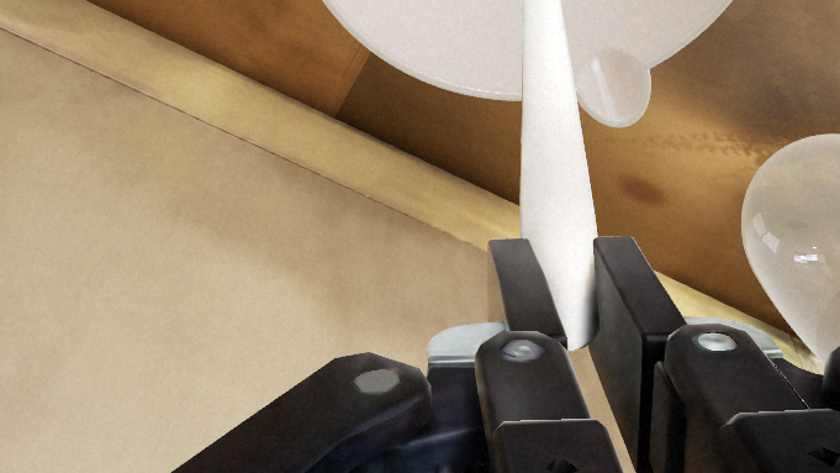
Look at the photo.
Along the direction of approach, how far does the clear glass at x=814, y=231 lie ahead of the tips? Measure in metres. 0.190 m
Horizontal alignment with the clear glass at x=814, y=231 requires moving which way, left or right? right
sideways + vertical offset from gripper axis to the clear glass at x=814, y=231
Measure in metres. 0.130 m to the right, 0.065 m down
